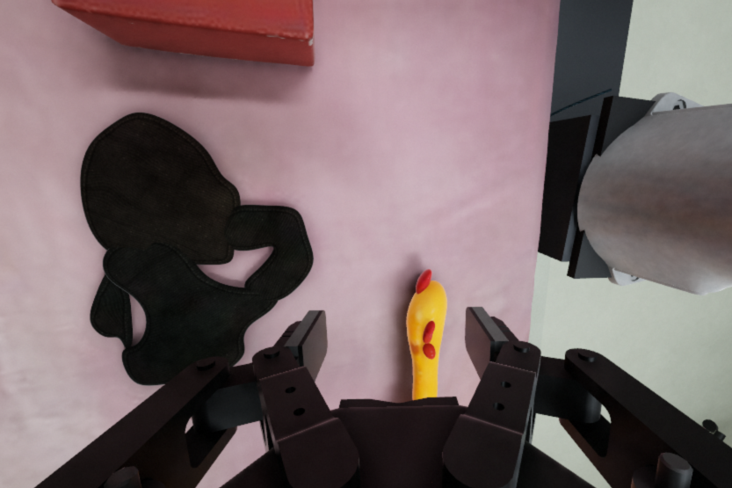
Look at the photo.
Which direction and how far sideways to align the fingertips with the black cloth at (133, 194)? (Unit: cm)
left: 17.6 cm
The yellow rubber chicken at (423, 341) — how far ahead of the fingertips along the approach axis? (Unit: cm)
about 9.3 cm
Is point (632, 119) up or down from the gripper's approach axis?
up
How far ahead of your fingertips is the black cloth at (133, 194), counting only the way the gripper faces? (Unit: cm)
about 7.8 cm
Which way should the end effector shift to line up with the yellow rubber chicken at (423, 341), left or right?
right
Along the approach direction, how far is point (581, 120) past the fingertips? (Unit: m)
about 0.174 m
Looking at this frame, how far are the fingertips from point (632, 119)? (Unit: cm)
about 29.8 cm
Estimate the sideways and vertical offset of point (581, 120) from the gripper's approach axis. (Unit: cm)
right: 17.7 cm; up: 12.9 cm
